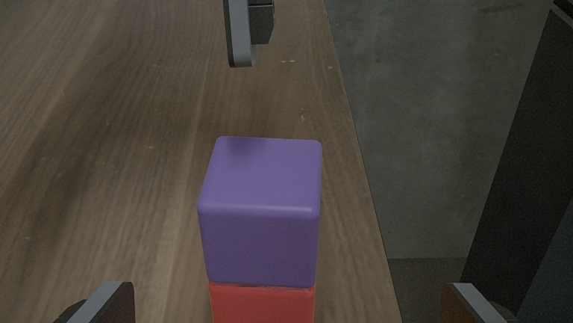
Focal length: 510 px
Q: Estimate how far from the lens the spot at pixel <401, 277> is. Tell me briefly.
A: Estimated at 1339 mm.
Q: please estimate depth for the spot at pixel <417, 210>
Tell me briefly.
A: 1274 mm.
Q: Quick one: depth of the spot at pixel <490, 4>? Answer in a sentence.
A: That's 957 mm.
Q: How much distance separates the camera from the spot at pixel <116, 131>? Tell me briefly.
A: Maybe 347 mm.
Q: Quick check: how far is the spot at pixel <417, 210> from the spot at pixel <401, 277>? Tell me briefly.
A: 195 mm or so.
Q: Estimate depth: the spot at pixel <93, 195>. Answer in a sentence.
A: It's about 297 mm away.
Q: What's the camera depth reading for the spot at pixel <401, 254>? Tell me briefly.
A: Roughly 1372 mm from the viewpoint.
